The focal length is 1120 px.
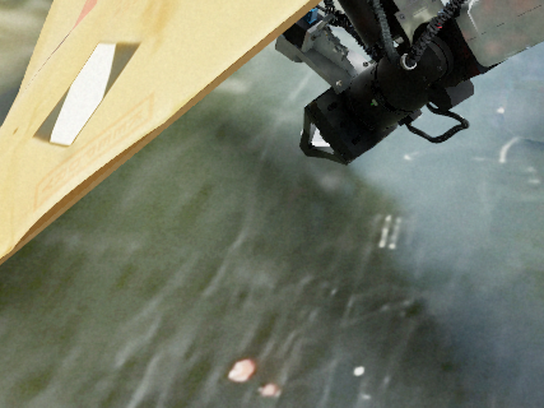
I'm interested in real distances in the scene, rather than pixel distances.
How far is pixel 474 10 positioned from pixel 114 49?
302 mm

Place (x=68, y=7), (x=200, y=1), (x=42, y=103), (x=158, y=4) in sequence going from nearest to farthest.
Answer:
(x=200, y=1) → (x=158, y=4) → (x=42, y=103) → (x=68, y=7)

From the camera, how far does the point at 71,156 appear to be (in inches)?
34.49

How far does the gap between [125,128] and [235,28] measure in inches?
4.68

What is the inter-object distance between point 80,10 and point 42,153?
256 millimetres

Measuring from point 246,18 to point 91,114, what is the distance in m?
0.184

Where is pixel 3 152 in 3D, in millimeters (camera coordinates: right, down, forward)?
(-248, -48, 1025)

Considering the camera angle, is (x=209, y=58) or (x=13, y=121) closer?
(x=209, y=58)

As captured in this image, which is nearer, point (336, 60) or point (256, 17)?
point (256, 17)

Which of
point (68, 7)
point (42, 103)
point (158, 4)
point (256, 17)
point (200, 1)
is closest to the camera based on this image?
point (256, 17)

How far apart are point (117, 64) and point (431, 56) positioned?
9.97 inches

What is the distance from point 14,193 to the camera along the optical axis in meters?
0.937

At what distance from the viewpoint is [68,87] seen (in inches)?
38.61

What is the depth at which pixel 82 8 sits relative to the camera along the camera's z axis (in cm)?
113.3

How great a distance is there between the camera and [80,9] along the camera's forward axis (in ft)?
3.725

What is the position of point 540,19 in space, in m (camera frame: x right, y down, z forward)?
(0.193, -0.132, 0.805)

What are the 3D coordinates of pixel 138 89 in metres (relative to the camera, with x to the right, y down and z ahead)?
(-0.102, -0.087, 0.847)

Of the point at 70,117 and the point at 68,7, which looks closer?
the point at 70,117

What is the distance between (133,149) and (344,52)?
0.963 feet

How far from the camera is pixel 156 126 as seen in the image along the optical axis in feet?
2.617

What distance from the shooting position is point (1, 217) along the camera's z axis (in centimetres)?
93.9

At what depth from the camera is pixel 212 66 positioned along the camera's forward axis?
77.4cm

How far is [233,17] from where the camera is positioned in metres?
0.788
